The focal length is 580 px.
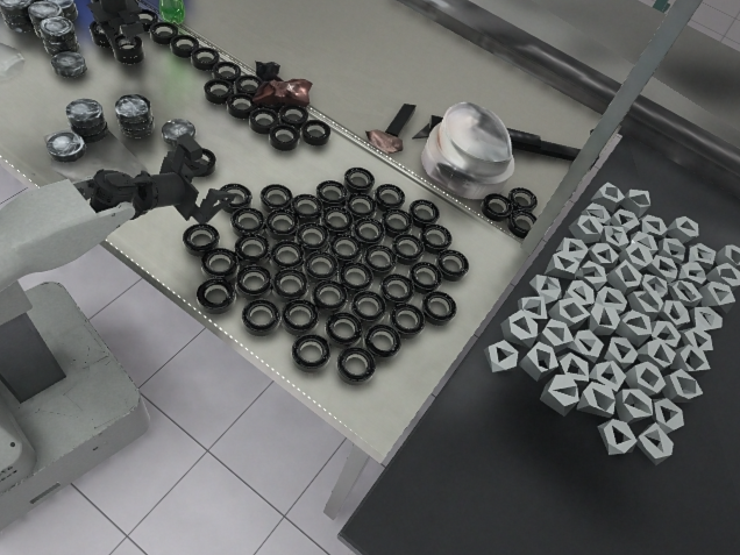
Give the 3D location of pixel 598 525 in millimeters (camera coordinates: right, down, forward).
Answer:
(406, 440, 1028)

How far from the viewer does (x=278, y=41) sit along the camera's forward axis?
1.618 m

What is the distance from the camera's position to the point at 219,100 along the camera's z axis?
1424 millimetres

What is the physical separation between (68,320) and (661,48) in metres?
1.569

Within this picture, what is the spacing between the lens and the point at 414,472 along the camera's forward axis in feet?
3.359

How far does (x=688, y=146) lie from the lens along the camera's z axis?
1614mm

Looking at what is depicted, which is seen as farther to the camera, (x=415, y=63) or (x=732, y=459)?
(x=415, y=63)

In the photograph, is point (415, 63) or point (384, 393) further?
point (415, 63)

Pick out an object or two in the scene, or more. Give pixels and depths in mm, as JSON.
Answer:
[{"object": "ring", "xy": [258, 269], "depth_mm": 1159}]

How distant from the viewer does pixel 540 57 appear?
173.5 centimetres

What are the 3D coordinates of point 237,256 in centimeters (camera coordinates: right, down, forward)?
(-26.9, -4.2, 117.1)

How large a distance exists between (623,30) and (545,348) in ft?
4.459

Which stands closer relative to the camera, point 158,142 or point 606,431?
point 606,431

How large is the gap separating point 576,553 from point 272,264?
0.770 m

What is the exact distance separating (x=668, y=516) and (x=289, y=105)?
1209 mm

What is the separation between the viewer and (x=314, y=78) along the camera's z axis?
1554 millimetres

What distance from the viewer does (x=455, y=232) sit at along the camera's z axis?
1331 millimetres

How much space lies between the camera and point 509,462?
1.064 metres
